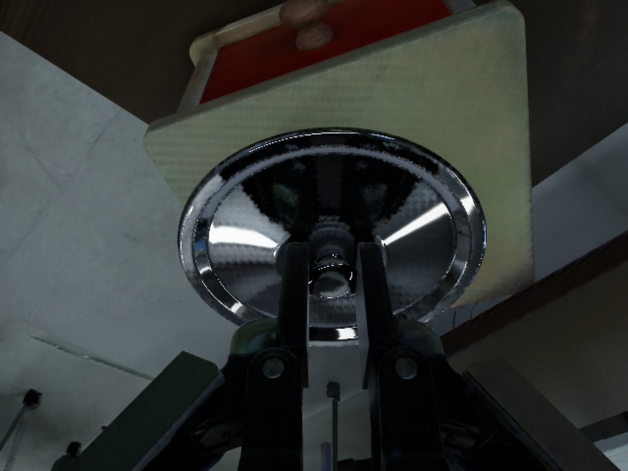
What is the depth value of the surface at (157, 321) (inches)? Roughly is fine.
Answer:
About 63 inches.
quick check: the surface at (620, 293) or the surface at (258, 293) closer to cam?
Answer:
The surface at (258, 293).
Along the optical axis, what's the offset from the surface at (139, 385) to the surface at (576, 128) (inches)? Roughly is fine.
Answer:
About -63 inches.
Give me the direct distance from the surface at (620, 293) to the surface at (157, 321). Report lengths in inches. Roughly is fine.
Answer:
About 62 inches.
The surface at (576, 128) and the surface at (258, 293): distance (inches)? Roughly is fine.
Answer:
About 10 inches.
